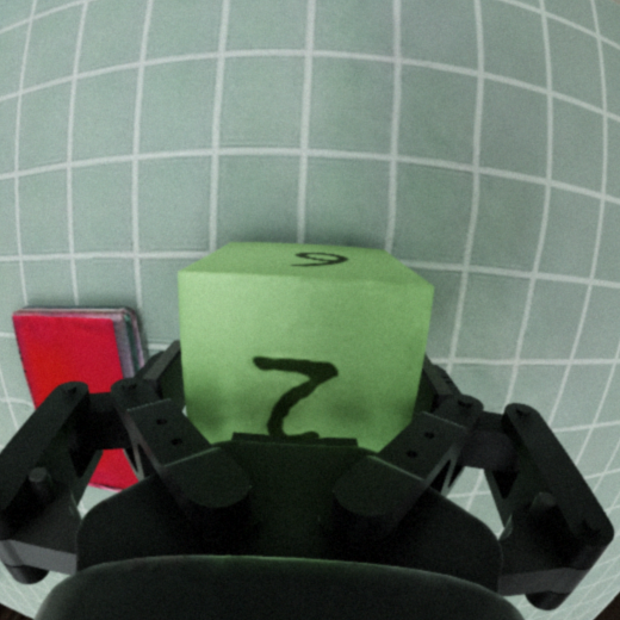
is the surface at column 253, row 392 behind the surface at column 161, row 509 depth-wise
Yes
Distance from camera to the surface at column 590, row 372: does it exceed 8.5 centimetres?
Yes
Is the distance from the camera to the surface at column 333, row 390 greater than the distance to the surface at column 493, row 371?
No
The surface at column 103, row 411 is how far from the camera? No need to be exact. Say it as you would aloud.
Ten centimetres
